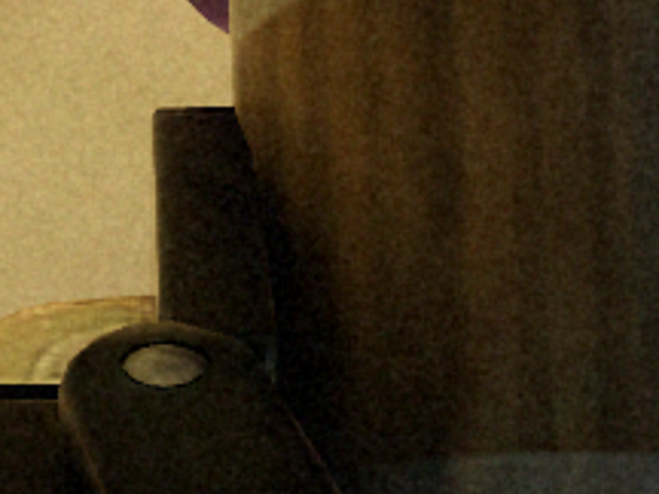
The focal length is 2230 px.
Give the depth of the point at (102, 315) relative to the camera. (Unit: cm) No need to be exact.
14 centimeters
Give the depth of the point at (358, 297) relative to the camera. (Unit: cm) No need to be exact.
15 centimeters
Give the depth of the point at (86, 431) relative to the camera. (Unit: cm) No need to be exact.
12 centimeters
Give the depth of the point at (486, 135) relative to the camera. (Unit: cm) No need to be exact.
15 centimeters
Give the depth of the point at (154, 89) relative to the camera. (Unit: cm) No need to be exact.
24 centimeters
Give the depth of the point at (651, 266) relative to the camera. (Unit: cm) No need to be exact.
14 centimeters
